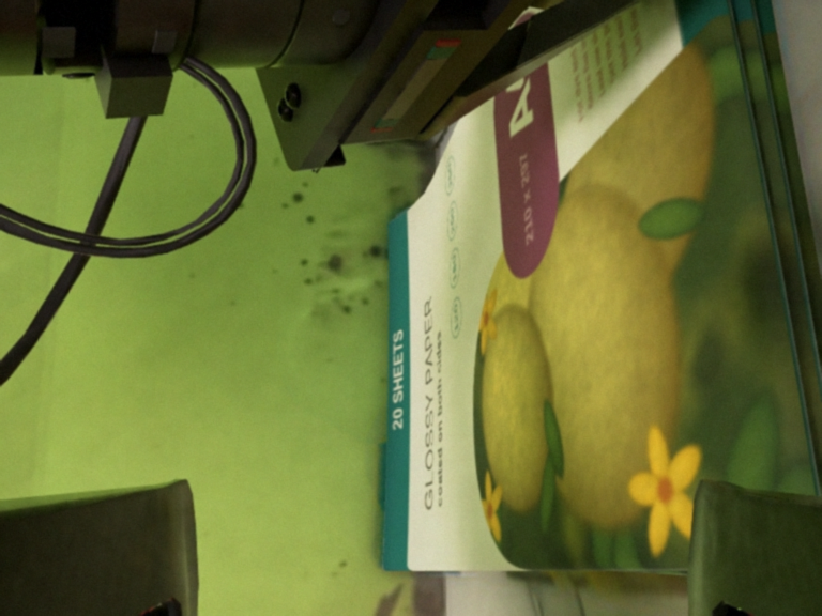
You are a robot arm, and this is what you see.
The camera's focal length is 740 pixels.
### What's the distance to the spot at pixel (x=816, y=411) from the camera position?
14.7 centimeters

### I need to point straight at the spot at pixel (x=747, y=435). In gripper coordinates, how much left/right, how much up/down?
right 6.7 centimeters and down 1.9 centimeters

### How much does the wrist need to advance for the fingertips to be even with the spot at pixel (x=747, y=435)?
8.1 centimeters

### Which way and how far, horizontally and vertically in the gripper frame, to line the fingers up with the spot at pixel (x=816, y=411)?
right 7.8 centimeters and down 1.2 centimeters

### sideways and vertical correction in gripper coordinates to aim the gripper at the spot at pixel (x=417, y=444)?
right 0.1 centimeters and down 11.8 centimeters

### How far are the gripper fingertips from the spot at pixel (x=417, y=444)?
35.1 centimeters

